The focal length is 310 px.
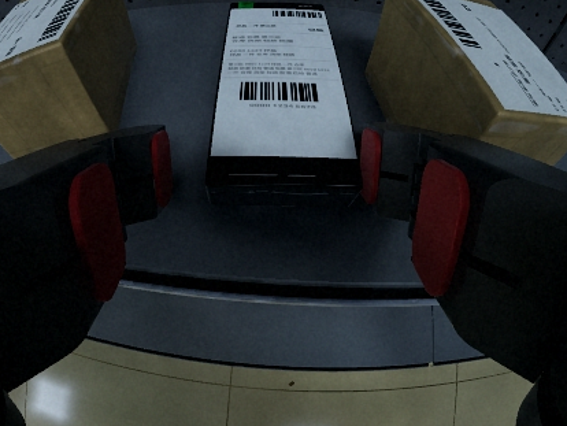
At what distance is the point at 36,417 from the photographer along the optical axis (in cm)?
55.9

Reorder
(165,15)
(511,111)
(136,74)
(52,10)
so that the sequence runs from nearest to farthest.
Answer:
(511,111) → (52,10) → (136,74) → (165,15)

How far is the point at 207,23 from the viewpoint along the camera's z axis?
255 millimetres

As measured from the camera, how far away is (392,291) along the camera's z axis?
0.539 feet

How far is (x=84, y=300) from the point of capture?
0.198 feet

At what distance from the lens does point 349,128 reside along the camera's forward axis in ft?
0.54

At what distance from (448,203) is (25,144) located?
0.24 metres

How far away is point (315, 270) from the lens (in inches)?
6.23

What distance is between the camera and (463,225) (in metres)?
0.06

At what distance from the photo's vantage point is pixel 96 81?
0.513ft

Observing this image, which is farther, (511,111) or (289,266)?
(289,266)

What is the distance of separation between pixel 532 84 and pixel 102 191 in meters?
0.19

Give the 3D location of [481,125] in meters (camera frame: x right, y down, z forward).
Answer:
(0.085, -0.037, 0.113)

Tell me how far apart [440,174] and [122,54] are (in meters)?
0.23

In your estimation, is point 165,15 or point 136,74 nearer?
point 136,74

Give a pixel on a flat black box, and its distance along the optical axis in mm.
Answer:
(306, 111), 168 mm

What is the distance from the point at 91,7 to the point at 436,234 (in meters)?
0.21

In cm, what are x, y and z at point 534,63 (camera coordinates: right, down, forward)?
(14.4, -8.3, 12.4)
